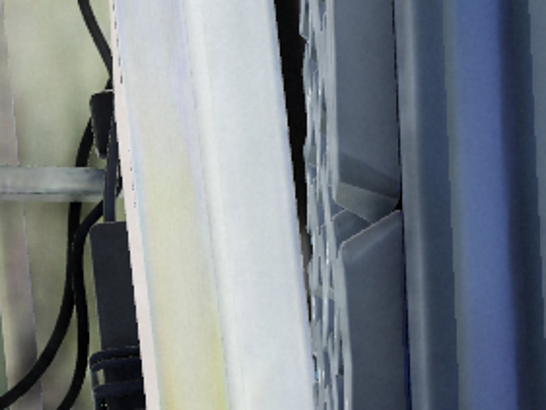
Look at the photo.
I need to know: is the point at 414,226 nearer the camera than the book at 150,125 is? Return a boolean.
true
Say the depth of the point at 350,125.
98 millimetres
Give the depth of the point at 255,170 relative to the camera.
290 millimetres
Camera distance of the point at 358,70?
98 millimetres
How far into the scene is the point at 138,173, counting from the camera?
326 millimetres
